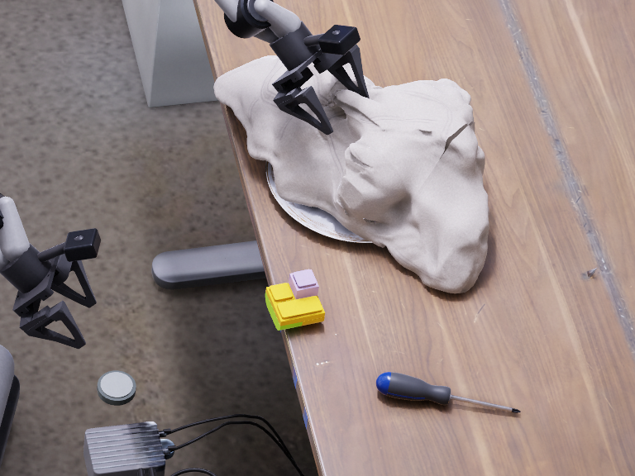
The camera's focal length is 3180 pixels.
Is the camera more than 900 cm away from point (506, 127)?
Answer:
No
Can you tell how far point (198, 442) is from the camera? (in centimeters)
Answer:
I'd estimate 529 cm.
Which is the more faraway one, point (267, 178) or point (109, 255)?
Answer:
My answer is point (109, 255).
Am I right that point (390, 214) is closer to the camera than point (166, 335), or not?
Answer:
Yes
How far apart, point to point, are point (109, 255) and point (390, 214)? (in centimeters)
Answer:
Just about 122 cm.
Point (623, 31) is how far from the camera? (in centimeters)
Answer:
479 cm.
